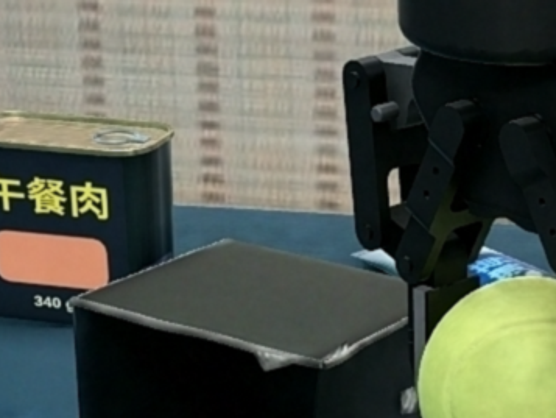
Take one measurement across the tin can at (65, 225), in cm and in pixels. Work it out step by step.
Actual size: about 9.8 cm
Edges: (65, 114), (65, 324)
Size in pixels = 324 - 114 = 210 px
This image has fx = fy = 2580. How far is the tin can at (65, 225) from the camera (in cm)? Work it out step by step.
Distance from the camera = focal length * actual size / size in pixels = 2580 * 9.8 / 210 = 120.4 cm
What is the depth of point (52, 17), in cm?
136.8
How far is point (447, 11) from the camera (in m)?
0.704
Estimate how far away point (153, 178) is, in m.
1.143
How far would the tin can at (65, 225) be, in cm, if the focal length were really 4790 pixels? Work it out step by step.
Distance from the camera = focal length * actual size / size in pixels = 4790 * 9.8 / 210 = 223.5 cm
